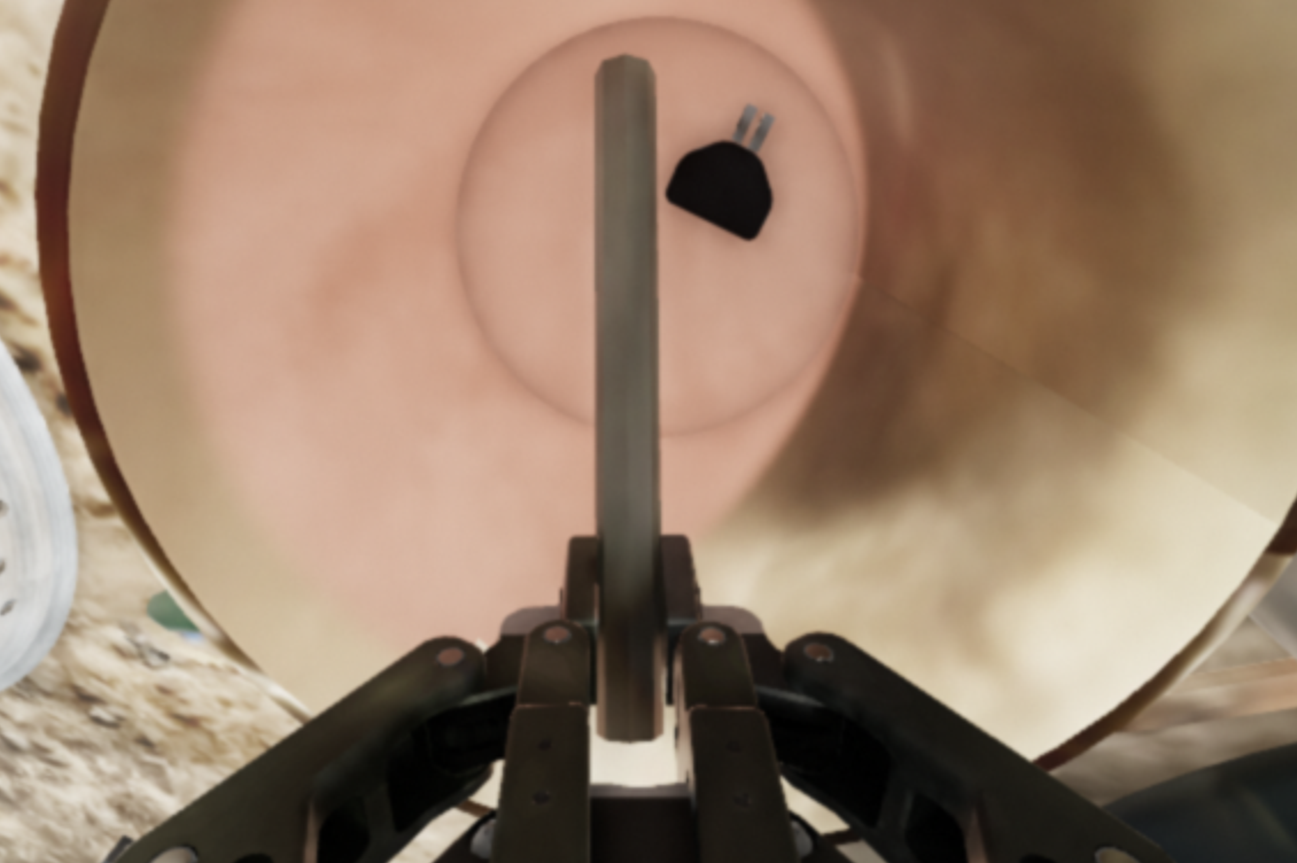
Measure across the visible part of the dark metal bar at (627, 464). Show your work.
True span ≈ 16.5 cm
Endpoints: (623, 55), (630, 743)
Span in pixels = √((630 − 623)² + (743 − 55)²) = 688 px
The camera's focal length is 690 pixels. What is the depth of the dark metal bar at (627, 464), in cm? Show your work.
Depth = focal length × true span ÷ span in pixels = 690 × 16.5 ÷ 688 = 16.5 cm
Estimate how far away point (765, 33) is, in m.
0.231
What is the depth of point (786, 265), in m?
0.282
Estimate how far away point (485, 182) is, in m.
0.278
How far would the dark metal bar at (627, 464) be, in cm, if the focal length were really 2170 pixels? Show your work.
Depth = focal length × true span ÷ span in pixels = 2170 × 16.5 ÷ 688 = 52.0 cm
